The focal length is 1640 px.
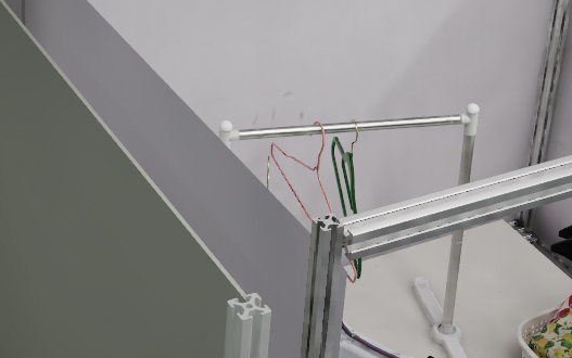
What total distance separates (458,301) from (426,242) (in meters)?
0.214

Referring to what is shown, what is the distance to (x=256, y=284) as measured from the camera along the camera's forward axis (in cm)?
229.3

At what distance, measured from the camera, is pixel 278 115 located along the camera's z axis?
3.310m

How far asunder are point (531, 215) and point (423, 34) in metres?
0.646

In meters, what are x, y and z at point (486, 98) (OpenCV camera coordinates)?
(0.440, -0.177, 3.595)

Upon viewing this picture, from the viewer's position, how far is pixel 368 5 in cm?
328.0

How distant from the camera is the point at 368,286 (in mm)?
3546

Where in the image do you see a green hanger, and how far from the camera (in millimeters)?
[351,168], 3104 millimeters

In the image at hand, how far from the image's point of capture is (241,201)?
2273mm

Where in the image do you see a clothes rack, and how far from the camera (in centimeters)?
(447, 333), 339.8 centimeters

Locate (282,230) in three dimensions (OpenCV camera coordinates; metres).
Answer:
(-0.004, 0.069, 2.181)

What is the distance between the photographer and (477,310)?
137.95 inches

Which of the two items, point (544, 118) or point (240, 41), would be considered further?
point (544, 118)

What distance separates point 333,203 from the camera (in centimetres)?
352.2

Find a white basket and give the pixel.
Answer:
[544, 316]

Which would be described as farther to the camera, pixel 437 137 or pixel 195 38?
pixel 437 137

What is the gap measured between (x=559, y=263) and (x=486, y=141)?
0.339 metres

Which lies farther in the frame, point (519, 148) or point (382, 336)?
point (519, 148)

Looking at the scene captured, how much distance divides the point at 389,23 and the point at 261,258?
1179 mm

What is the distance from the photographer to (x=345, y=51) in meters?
3.313
